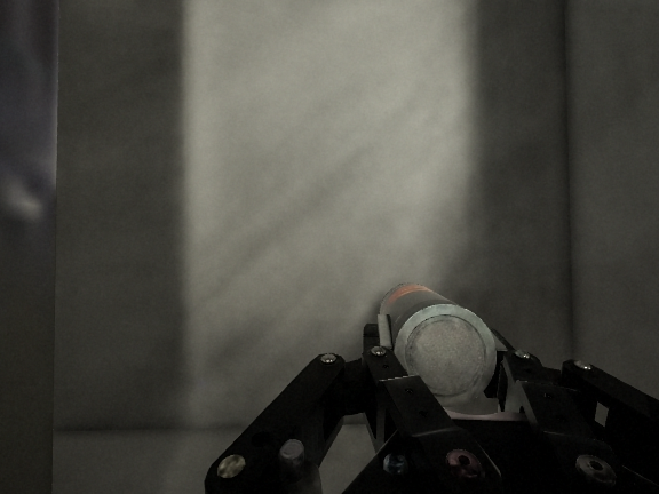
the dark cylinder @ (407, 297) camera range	15.5 cm
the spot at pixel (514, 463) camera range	7.0 cm
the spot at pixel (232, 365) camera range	24.5 cm
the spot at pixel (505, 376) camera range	11.1 cm
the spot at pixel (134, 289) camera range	25.1 cm
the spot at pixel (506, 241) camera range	23.4 cm
